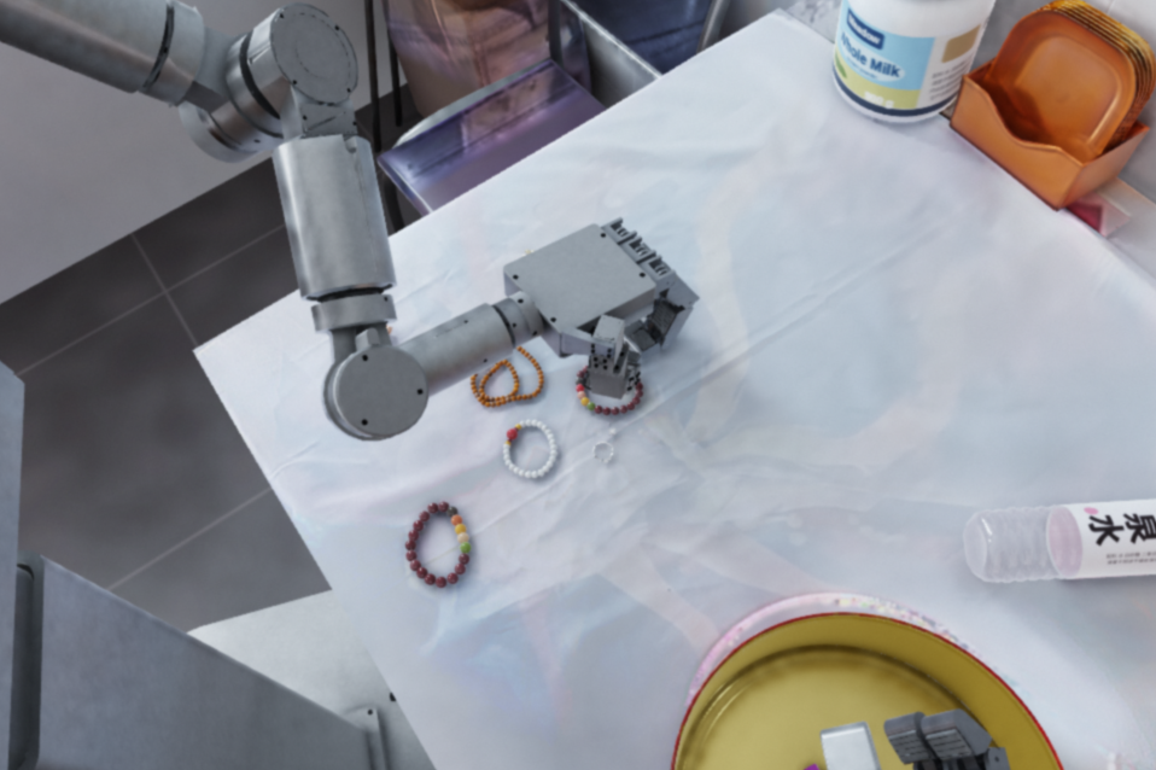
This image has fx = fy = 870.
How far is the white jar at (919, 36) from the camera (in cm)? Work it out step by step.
True span: about 14.5 cm
Endpoints: (838, 24), (978, 46)
Span in the image = sqrt((978 - 838)^2 + (46 - 24)^2) = 142 px
Depth = focal length * true span / span in the image = 870 * 14.5 / 142 = 88.8 cm
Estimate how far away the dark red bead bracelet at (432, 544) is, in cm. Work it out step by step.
True span: about 5.9 cm
Endpoints: (405, 544), (469, 544)
Span in the image = 469 - 405 = 64 px
Depth = focal length * true span / span in the image = 870 * 5.9 / 64 = 80.2 cm
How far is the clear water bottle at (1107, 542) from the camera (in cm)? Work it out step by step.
True span: about 6.0 cm
Endpoints: (1105, 502), (1110, 576)
Span in the image = sqrt((1110 - 1105)^2 + (576 - 502)^2) = 74 px
Depth = focal length * true span / span in the image = 870 * 6.0 / 74 = 70.5 cm
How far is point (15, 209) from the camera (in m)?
1.868
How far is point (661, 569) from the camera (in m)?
0.777
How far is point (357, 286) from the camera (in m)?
0.660
